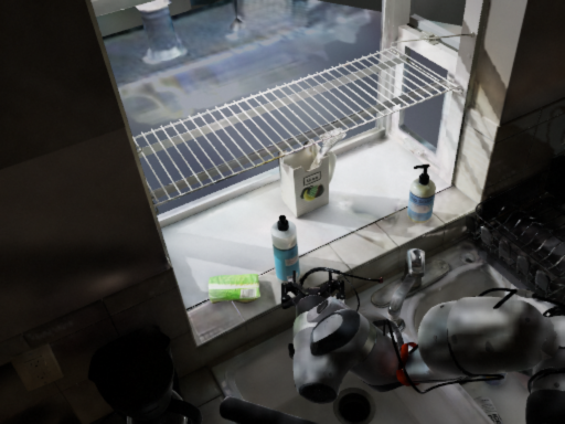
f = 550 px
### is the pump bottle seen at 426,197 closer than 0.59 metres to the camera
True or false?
false

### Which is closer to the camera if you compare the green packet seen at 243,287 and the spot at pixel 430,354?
the spot at pixel 430,354

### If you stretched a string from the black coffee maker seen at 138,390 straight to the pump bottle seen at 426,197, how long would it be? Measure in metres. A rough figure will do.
around 0.9 metres

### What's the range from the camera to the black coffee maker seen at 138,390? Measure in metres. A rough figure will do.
around 1.0 metres

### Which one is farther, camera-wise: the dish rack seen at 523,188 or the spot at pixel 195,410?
the dish rack seen at 523,188

